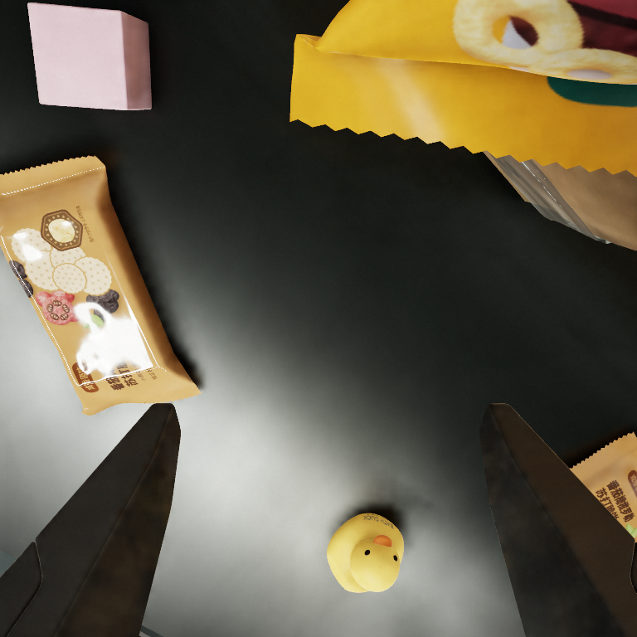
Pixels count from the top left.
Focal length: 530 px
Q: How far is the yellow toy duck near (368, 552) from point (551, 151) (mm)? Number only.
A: 264
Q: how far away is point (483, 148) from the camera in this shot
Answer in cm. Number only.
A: 9.2
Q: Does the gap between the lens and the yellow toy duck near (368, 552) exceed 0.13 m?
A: yes
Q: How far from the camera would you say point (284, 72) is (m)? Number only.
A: 0.237
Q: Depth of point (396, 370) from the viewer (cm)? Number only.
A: 29.4
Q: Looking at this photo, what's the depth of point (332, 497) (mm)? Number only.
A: 326
